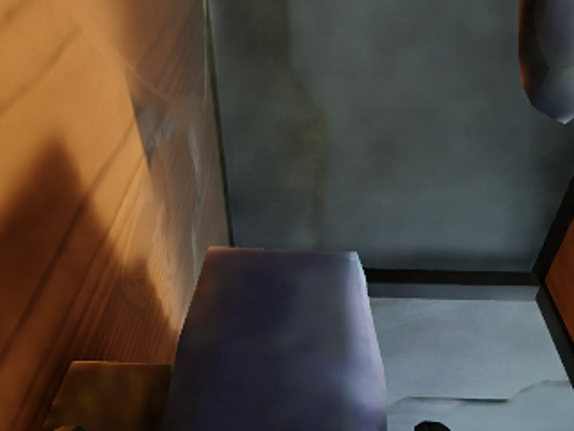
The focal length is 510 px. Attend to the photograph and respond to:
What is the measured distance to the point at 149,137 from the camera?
0.23m

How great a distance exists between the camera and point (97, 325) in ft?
0.54

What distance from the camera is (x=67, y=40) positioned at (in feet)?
0.52

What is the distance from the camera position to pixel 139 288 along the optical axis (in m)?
0.21

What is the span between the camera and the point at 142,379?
0.14m

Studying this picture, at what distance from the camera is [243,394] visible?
0.08 m

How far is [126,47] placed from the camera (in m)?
0.21
